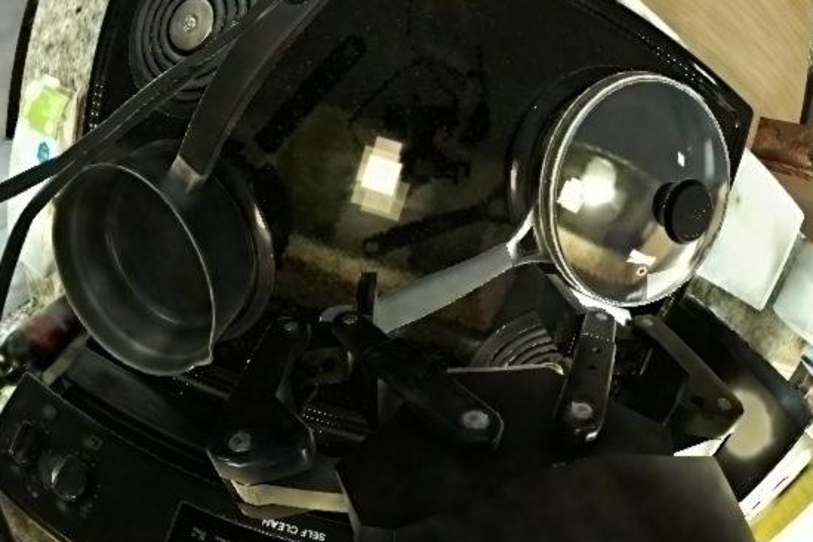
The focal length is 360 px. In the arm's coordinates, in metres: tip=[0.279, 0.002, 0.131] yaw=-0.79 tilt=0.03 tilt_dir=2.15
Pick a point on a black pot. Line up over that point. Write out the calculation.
Black pot: pixel (163, 313)
Going straight down, the gripper lands at: (434, 203)
Error right in the image ≈ -0.306 m
Error up in the image ≈ -0.130 m
Image right, in the arm's axes = (cos(yaw), sin(yaw)) = (cos(-0.79), sin(-0.79)) = (0.704, -0.710)
Image up, in the arm's axes = (-sin(yaw), cos(yaw)) = (0.710, 0.704)
Move = error right * image right + error up * image up = -0.306 * (0.704, -0.710) + (-0.130) * (0.710, 0.704) = (-0.308, 0.126) m
Goal = tip + move = (0.279, 0.002) + (-0.308, 0.126) = (-0.029, 0.128) m
Length of the move = sqrt((-0.308)^2 + 0.126^2) = 0.333 m
Lined up to begin with (within 0.02 m)? 0.333 >= 0.02, so no
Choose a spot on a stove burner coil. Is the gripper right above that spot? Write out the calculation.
Stove burner coil: pixel (197, 21)
Going straight down, the gripper lands at: (434, 203)
Error right in the image ≈ -0.229 m
Error up in the image ≈ 0.179 m
Image right, in the arm's axes = (cos(yaw), sin(yaw)) = (cos(-0.79), sin(-0.79)) = (0.704, -0.710)
Image up, in the arm's axes = (-sin(yaw), cos(yaw)) = (0.710, 0.704)
Move = error right * image right + error up * image up = -0.229 * (0.704, -0.710) + 0.179 * (0.710, 0.704) = (-0.034, 0.289) m
Goal = tip + move = (0.279, 0.002) + (-0.034, 0.289) = (0.245, 0.291) m
Length of the move = sqrt((-0.034)^2 + 0.289^2) = 0.291 m
Lined up (within 0.02 m)? 0.291 >= 0.02, so no
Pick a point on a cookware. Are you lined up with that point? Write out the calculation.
Cookware: pixel (652, 209)
Going straight down, the gripper lands at: (434, 203)
Error right in the image ≈ 0.165 m
Error up in the image ≈ 0.027 m
Image right, in the arm's axes = (cos(yaw), sin(yaw)) = (cos(-0.79), sin(-0.79)) = (0.704, -0.710)
Image up, in the arm's axes = (-sin(yaw), cos(yaw)) = (0.710, 0.704)
Move = error right * image right + error up * image up = 0.165 * (0.704, -0.710) + 0.027 * (0.710, 0.704) = (0.135, -0.098) m
Goal = tip + move = (0.279, 0.002) + (0.135, -0.098) = (0.414, -0.096) m
Length of the move = sqrt(0.135^2 + (-0.098)^2) = 0.167 m
Lined up (within 0.02 m)? 0.167 >= 0.02, so no
